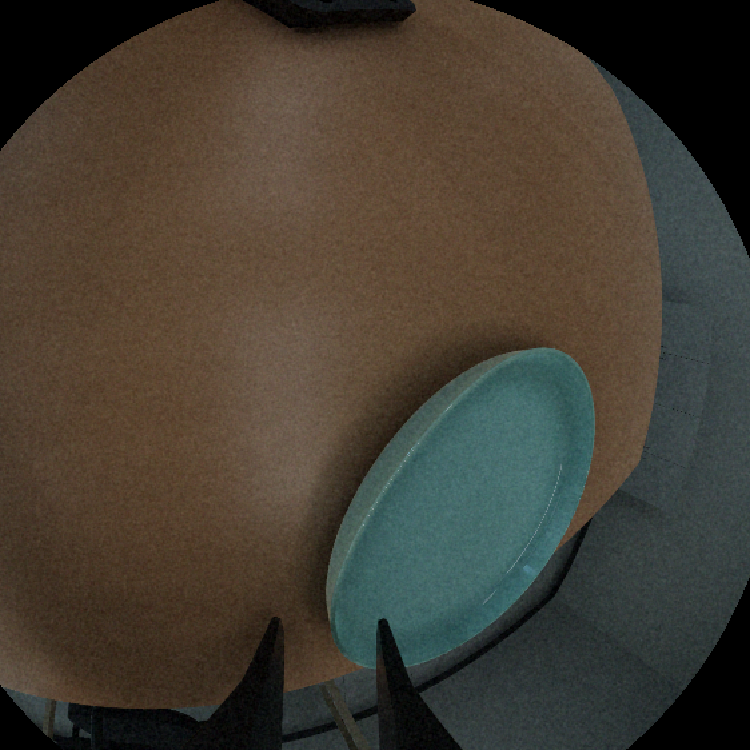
Query: If the end effector travels 70 millimeters straight along where it's pointed, does it stop short of the turquoise dish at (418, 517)? (yes/no)
Result: no
Query: Compute the distance along the gripper's forward axis from the finger tips to the surface at (535, 195).
Result: about 65 millimeters
Query: Does the turquoise dish lie left or right of the jaws?
Result: right
Query: How far ahead of the fingertips, along the approach axis, is the surface at (215, 368)?
Result: about 10 millimeters
Query: In the direction the gripper is pointing, how far off is the surface at (362, 311)?
Result: about 27 millimeters
Query: To get the tool pointing straight at the surface at (362, 311), which way do I go and by how much?
Result: 11 millimeters right, 103 millimeters up
Query: To line the tool tip up with the turquoise dish, do you move up or down in the image?
Result: up
Query: The surface at (215, 368) — how much sideways and how much up or down to line up?
Result: 29 millimeters left, 89 millimeters up
